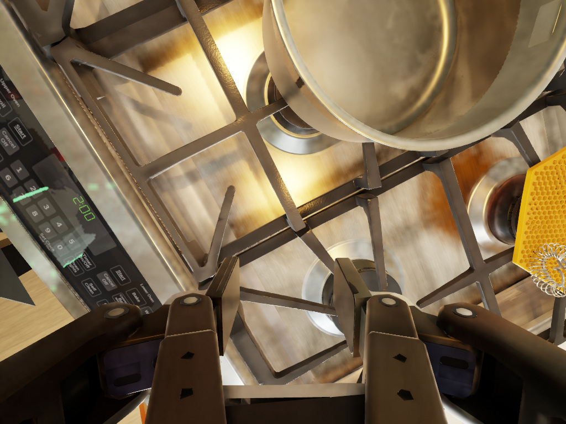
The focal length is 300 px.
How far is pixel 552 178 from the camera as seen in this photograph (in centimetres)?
29.8

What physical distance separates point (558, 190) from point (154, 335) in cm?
38.3

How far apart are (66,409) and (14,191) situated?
292mm

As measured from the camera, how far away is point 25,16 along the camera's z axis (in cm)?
21.1

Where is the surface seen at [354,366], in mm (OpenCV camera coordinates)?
(97, 211, 406)

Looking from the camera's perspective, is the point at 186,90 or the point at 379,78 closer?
the point at 379,78

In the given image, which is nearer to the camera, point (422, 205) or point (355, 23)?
point (355, 23)

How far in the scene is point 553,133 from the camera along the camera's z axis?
1.241 ft

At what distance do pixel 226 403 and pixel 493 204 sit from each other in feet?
1.347

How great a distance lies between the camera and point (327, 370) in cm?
40.1

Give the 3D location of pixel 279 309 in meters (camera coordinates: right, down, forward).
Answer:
(-0.004, 0.122, 0.372)

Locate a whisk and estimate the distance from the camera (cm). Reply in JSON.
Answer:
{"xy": [562, 266], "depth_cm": 28.0}

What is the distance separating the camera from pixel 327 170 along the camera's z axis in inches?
13.53

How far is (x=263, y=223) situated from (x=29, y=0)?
26.2cm

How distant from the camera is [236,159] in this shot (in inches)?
12.82

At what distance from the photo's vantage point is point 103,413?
7.5 centimetres

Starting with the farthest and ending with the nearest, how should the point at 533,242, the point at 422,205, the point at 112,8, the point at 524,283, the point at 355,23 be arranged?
the point at 524,283 → the point at 422,205 → the point at 533,242 → the point at 112,8 → the point at 355,23

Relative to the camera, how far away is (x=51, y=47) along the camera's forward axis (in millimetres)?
219
